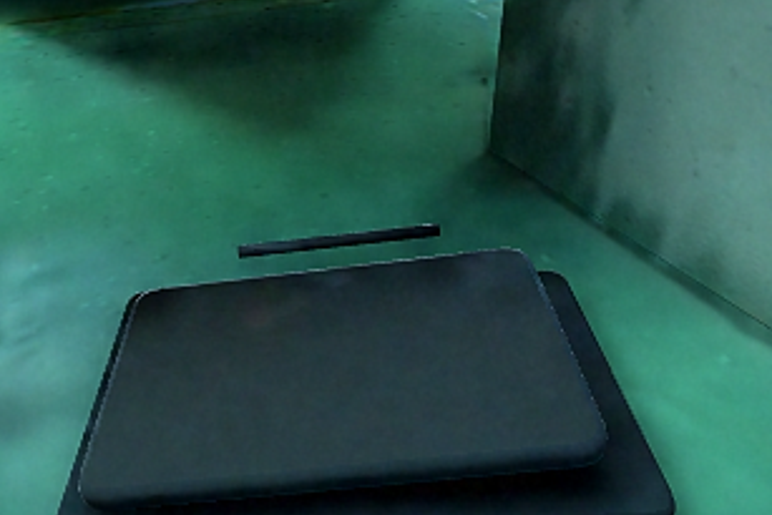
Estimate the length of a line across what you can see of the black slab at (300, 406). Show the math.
True size ≈ 17.0 cm
Edge pixels: (90, 416), (623, 392)
Size in pixels = √((623 - 90)² + (416 - 392)²) = 534 px
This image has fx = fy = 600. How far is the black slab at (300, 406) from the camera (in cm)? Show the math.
Distance from the camera = focal length × true size / size in pixels = 600 × 17.0 / 534 = 19.1 cm
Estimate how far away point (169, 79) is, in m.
0.441
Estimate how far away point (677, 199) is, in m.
0.243
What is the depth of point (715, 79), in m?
0.213
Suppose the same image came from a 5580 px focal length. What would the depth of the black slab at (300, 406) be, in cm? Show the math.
Distance from the camera = focal length × true size / size in pixels = 5580 × 17.0 / 534 = 177.6 cm
